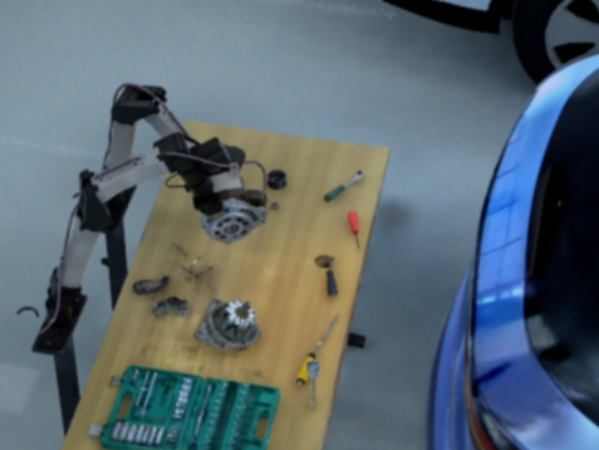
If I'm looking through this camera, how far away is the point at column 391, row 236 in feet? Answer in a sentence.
The depth of the point at column 391, row 236 is 17.4 feet.
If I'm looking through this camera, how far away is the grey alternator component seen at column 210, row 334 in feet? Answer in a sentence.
The depth of the grey alternator component seen at column 210, row 334 is 12.7 feet.
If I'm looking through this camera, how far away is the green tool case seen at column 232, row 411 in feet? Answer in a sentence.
The depth of the green tool case seen at column 232, row 411 is 12.2 feet.
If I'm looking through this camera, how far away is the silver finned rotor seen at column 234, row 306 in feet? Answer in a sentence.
The depth of the silver finned rotor seen at column 234, row 306 is 12.7 feet.
